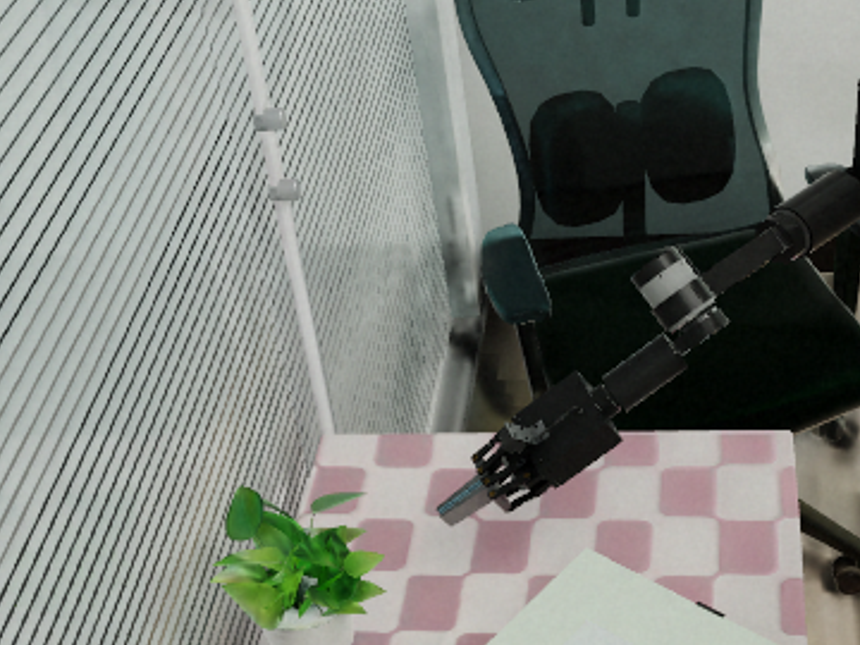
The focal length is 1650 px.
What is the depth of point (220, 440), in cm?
193.7
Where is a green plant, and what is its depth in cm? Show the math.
Position in the image: (304, 629)
Endpoints: (219, 560), (367, 613)
Apparent size = √((367 - 219)² + (613 - 560)²) = 157 px
Real size ≈ 16.4 cm
Distance from the camera = focal length · real size / apparent size = 1650 · 16.4 / 157 = 172.4 cm
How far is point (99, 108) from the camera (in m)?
1.592
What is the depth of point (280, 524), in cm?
180.3
